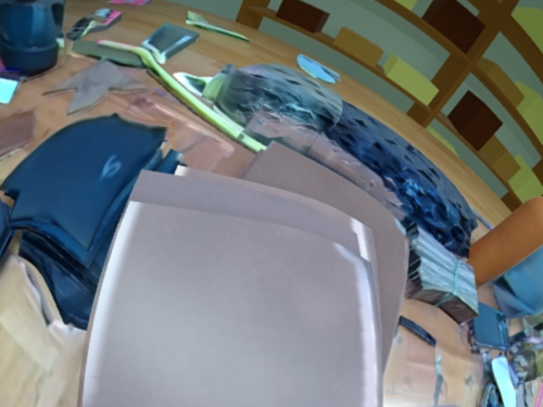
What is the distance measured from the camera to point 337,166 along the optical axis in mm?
290

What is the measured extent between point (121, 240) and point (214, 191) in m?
0.07

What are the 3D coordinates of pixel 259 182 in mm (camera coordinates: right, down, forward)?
(-10, -16, 200)

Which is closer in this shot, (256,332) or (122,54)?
(256,332)

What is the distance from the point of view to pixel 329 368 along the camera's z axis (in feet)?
0.38

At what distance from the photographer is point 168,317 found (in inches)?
4.06

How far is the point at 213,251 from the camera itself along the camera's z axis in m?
0.13

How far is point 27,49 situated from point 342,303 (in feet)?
1.59

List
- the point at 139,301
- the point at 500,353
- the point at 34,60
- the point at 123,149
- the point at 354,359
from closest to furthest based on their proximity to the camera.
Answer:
the point at 139,301 → the point at 354,359 → the point at 123,149 → the point at 34,60 → the point at 500,353

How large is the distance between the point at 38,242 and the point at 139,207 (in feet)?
0.31

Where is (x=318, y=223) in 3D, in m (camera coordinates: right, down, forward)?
(0.035, 0.014, 0.185)

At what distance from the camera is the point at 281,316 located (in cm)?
12.5

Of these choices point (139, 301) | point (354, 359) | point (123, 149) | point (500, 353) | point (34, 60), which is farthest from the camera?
point (500, 353)

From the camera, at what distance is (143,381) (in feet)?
0.26

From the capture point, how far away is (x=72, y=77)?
25.8cm

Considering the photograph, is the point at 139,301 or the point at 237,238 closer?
the point at 139,301

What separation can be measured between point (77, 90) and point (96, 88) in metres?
0.03

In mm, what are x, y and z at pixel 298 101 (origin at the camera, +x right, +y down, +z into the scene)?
(33, -125, 294)

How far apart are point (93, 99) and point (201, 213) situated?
25.1 cm

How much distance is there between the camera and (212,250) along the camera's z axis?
0.13 m

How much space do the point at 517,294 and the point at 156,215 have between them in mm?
535

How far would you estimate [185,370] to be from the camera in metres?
0.09
